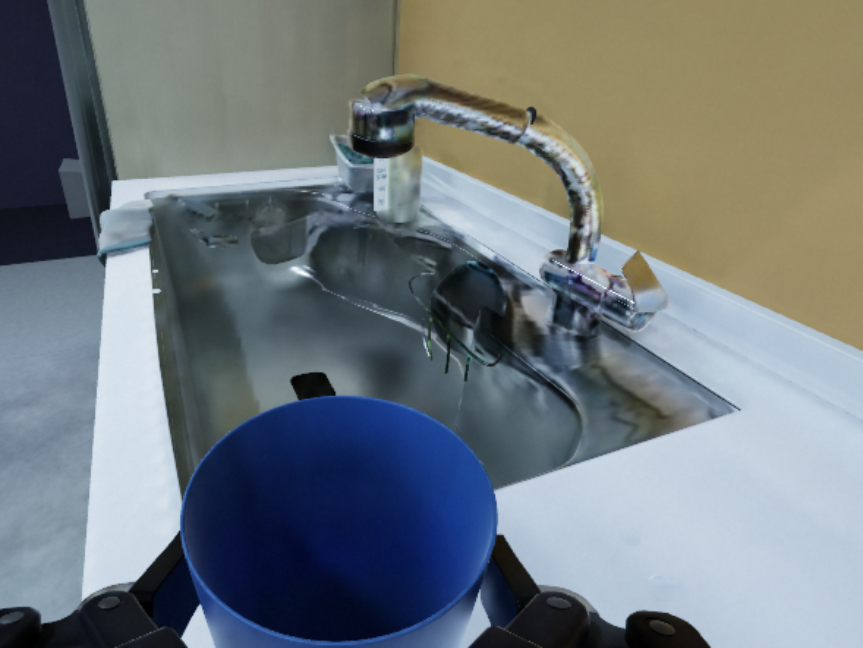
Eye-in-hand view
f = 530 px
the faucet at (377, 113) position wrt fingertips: Right by 1.6 centimeters, up by 23.3 centimeters and forward by 27.1 centimeters
